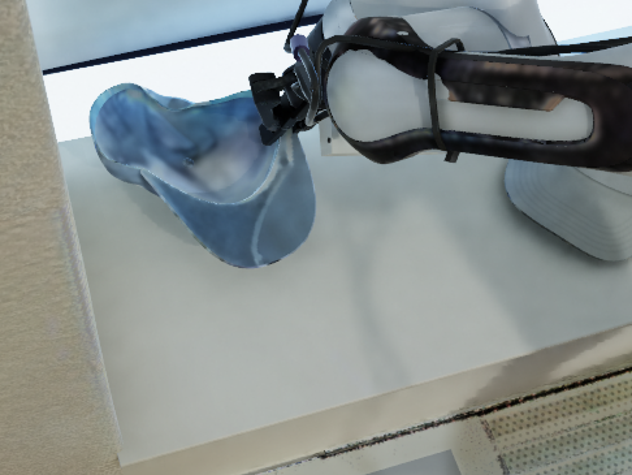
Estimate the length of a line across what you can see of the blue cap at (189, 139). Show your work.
Actual span ≈ 23.3 cm
Opposite edges: (119, 83), (309, 235)
Apparent span = √((309 - 119)² + (235 - 83)²) = 243 px
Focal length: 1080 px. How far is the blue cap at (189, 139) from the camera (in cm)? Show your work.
Distance = focal length · actual span / apparent span = 1080 · 23.3 / 243 = 103.6 cm
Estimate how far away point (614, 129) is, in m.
0.605
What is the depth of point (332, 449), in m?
1.141
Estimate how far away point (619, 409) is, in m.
1.188
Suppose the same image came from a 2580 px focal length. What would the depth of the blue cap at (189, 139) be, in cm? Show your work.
Distance = focal length · actual span / apparent span = 2580 · 23.3 / 243 = 247.4 cm
